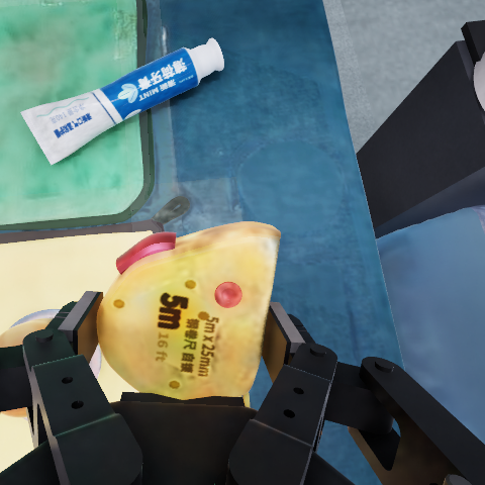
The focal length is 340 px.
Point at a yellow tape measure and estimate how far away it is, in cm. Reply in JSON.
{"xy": [207, 344], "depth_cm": 13.6}
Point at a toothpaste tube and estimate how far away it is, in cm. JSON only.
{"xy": [139, 90], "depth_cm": 31.3}
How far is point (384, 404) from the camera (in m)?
0.09
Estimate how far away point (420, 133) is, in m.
0.43
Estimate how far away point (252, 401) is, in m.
0.28
